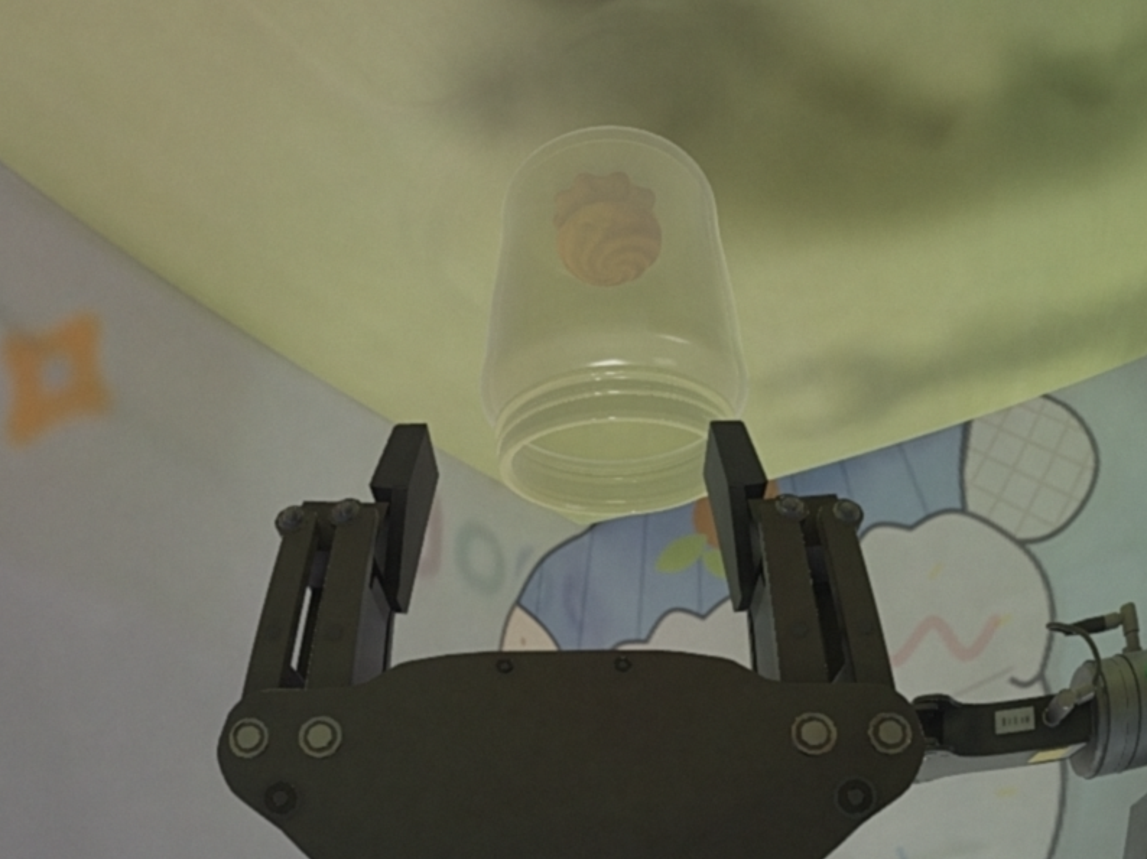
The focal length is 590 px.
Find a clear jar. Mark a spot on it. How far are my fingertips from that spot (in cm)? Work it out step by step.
Where the fingertips would meet: pixel (569, 454), depth ~ 12.2 cm
Clear jar: pixel (584, 267), depth ~ 16.2 cm
Forward = object depth - fingertip depth = 16.2 - 12.2 = 4.0 cm
Right of the fingertips ~ 0.4 cm
Down from the fingertips ~ -4.7 cm
Total distance = sqrt(forward**2 + right**2 + down**2) = sqrt(4.0**2 + 0.4**2 + (-4.7)**2) = 6.2 cm
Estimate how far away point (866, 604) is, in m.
0.076
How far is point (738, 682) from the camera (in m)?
0.066
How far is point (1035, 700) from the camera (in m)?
0.173
